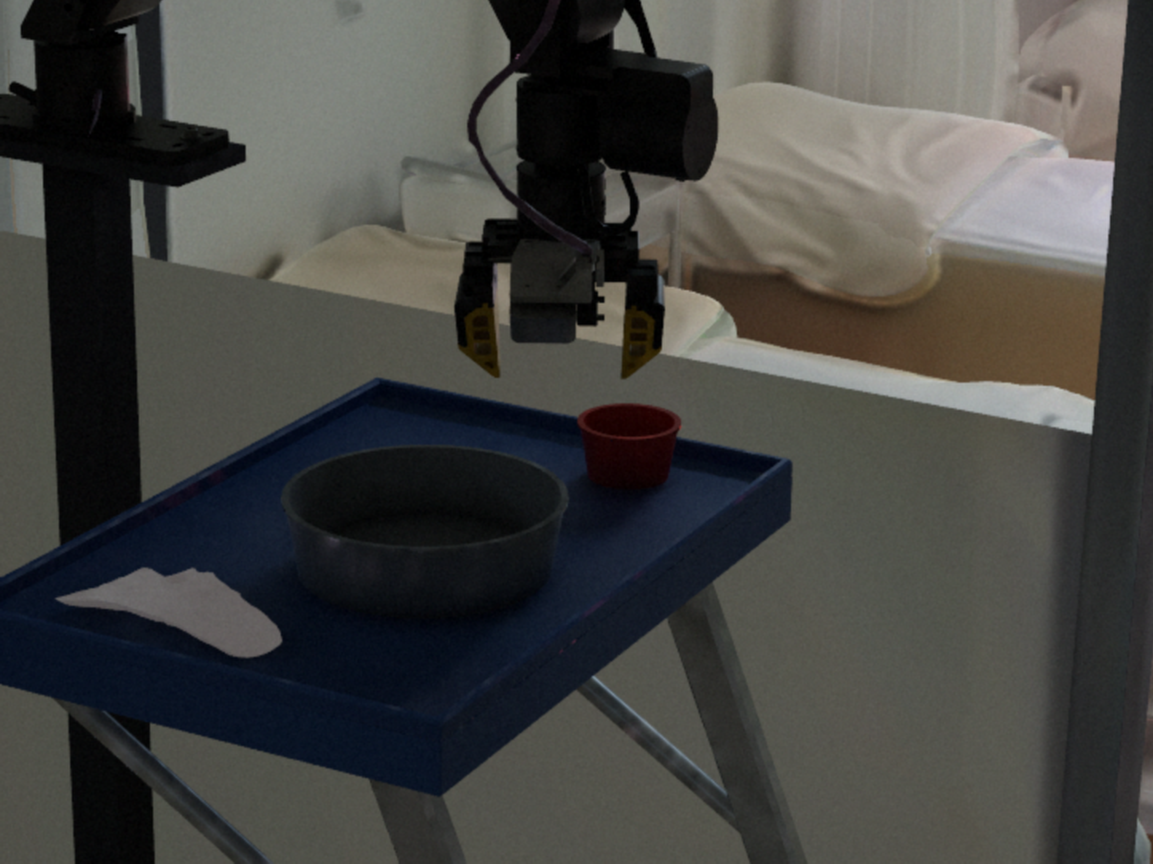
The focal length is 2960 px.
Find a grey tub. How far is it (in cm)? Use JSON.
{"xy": [424, 514], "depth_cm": 196.1}
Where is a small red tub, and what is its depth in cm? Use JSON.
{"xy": [627, 431], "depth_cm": 207.9}
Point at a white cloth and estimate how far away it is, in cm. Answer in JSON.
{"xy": [236, 617], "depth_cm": 178.2}
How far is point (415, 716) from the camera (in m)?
1.663
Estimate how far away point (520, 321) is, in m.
1.854
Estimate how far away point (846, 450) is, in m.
2.344
